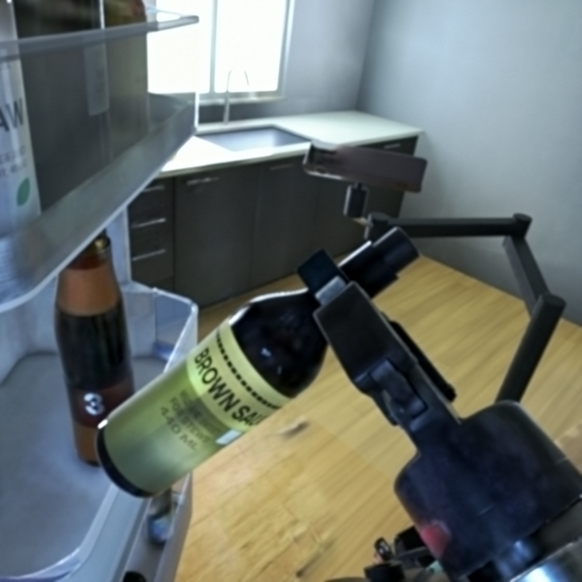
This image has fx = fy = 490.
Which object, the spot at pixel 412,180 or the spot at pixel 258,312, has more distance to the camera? spot at pixel 412,180
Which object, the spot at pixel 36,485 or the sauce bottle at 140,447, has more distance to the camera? spot at pixel 36,485
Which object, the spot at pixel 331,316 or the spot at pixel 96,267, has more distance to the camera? spot at pixel 96,267
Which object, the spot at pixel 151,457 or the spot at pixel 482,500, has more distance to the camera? spot at pixel 151,457
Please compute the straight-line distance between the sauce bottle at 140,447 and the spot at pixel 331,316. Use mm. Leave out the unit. 147
